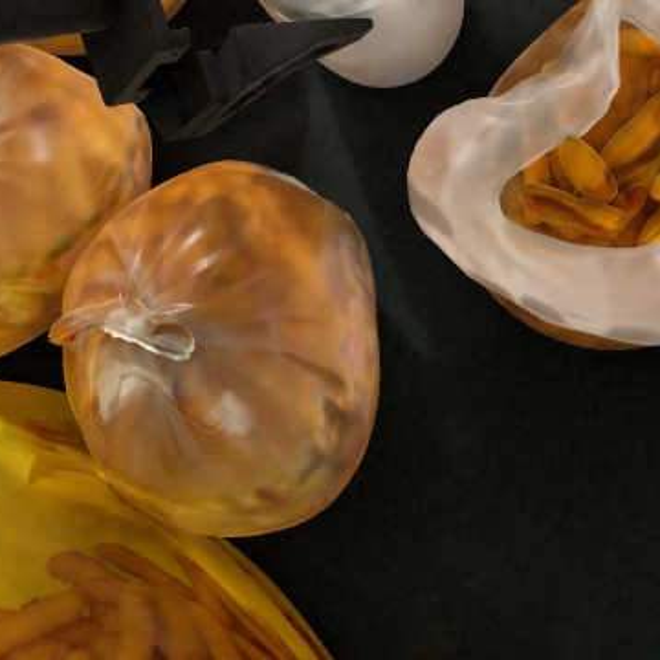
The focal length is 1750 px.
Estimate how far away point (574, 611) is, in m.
0.829
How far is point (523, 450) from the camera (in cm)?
83.5
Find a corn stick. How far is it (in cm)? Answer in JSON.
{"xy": [648, 120], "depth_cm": 73.9}
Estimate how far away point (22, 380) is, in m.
0.849
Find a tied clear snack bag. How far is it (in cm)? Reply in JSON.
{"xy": [274, 360], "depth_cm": 72.9}
